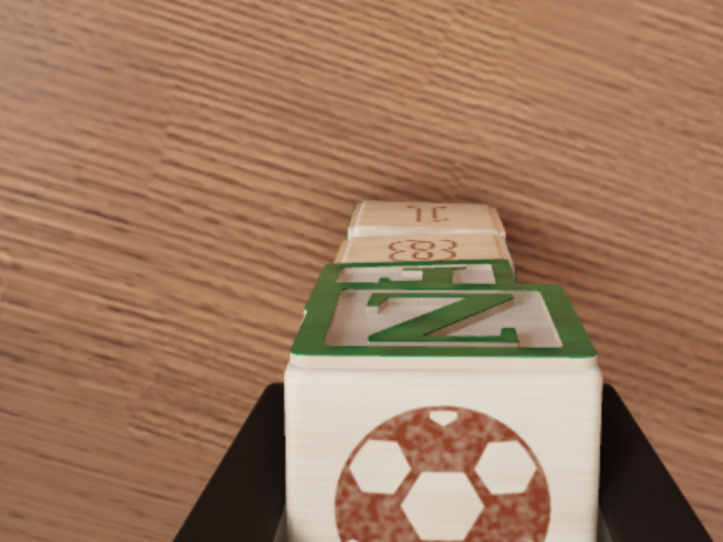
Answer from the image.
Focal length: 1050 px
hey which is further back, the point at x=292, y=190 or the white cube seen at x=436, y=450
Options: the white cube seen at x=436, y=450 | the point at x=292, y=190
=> the point at x=292, y=190
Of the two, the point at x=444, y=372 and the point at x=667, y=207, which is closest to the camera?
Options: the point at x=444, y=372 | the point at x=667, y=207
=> the point at x=444, y=372
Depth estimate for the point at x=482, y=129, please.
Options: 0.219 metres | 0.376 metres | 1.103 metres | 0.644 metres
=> 0.219 metres
